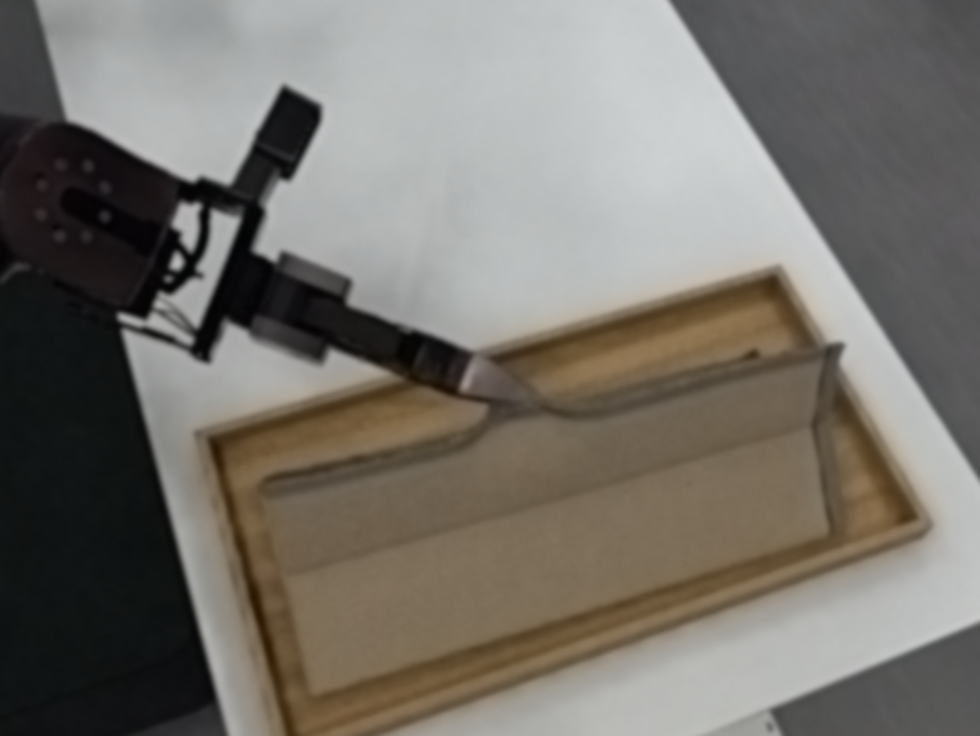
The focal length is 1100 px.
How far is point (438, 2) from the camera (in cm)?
110.9
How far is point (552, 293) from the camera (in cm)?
94.1
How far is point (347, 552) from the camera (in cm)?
73.2
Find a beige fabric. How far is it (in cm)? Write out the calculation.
Pixel: (599, 466)
Edges: (283, 580), (832, 409)
Span in pixels = √((832 - 283)² + (580 - 409)²) = 575 px
Physical span ≈ 41.0 cm
Depth = focal length · physical span / span in pixels = 1100 · 41.0 / 575 = 78.4 cm
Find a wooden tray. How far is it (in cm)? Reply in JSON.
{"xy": [583, 327], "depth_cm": 89.5}
